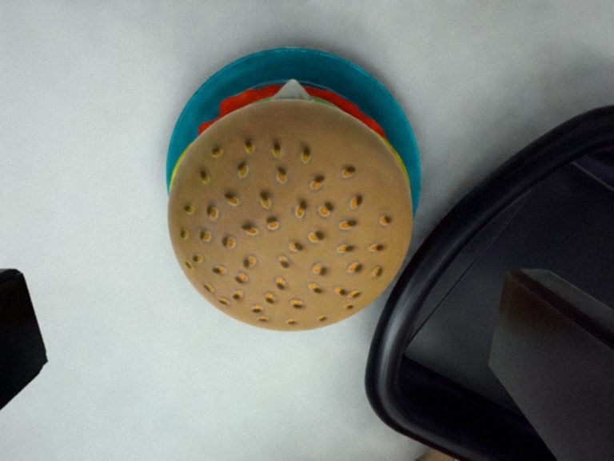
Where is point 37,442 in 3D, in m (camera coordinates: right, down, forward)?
(-0.150, 0.118, 0.195)

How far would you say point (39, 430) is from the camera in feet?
0.63

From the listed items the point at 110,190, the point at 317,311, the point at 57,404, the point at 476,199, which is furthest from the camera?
the point at 57,404

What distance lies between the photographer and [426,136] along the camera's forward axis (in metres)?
0.14

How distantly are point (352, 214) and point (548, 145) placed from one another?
77mm

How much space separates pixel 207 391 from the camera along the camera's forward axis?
18.3 centimetres

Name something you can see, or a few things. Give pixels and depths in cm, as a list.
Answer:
- hamburger toy (336,204): 8.0 cm

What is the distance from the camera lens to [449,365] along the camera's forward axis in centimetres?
17.5

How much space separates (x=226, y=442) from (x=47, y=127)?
178 mm

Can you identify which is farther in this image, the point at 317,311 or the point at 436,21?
the point at 436,21

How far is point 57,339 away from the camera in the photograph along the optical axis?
0.17 meters

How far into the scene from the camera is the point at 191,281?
0.317 ft

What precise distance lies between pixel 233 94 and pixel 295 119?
61 mm

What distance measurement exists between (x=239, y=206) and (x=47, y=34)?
0.379 ft

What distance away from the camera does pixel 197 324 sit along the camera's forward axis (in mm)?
170

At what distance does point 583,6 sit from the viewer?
0.12 m

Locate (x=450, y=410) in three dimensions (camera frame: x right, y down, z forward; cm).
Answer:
(6.7, 8.4, 16.4)

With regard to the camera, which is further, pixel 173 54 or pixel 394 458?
pixel 394 458
